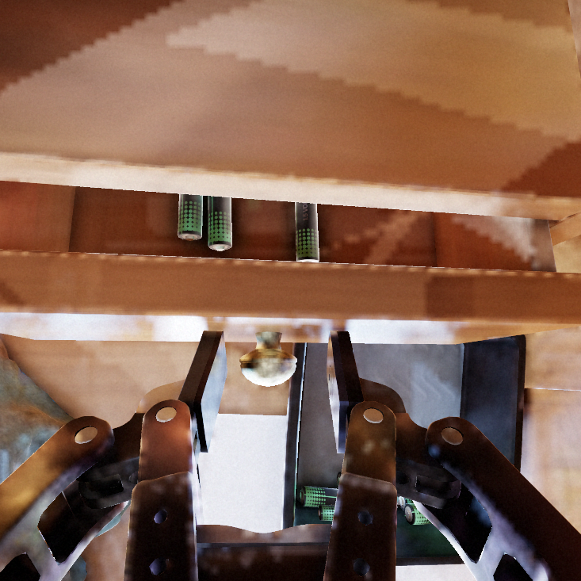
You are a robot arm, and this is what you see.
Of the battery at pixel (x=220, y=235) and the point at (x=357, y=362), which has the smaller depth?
The battery at pixel (x=220, y=235).
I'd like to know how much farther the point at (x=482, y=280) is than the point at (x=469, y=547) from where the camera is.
2.7 centimetres.
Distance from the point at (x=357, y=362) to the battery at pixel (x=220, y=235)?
19.1 centimetres.
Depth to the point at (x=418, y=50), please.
12.1 centimetres.
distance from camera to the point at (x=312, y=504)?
30.4 centimetres.
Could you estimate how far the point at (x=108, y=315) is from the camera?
10.6 centimetres.
